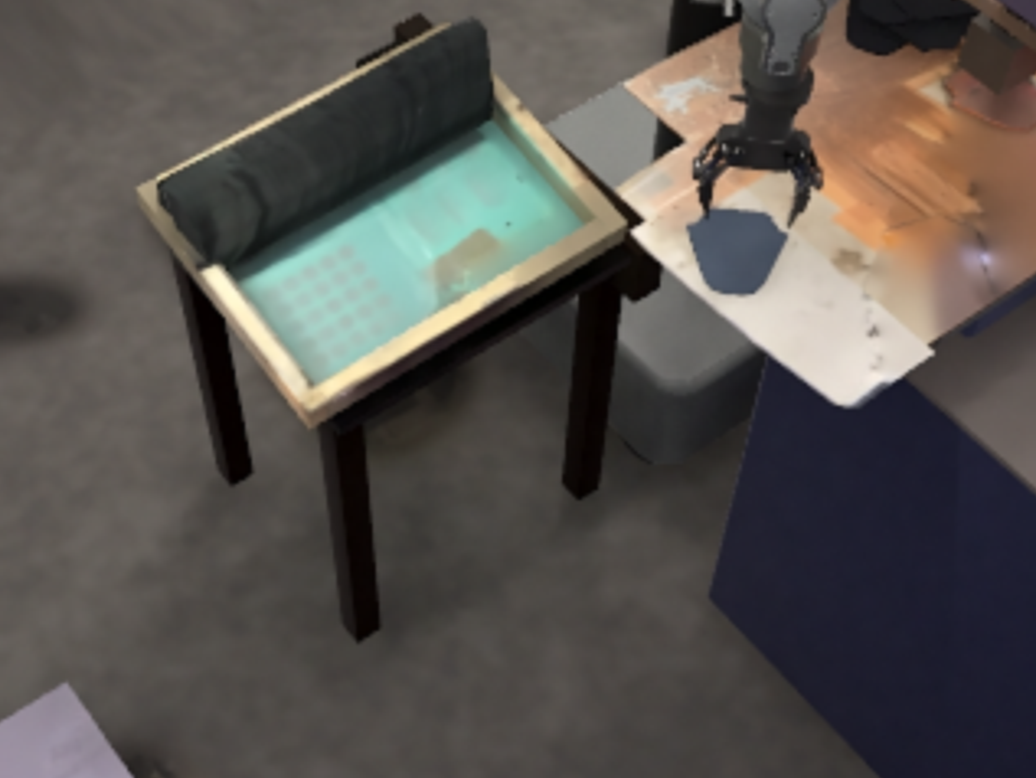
the dark roll located at column 191, row 197 z distance from camera: 2.05 metres.
required jaw opening for the dark roll located at column 191, row 197: 0.10 metres.
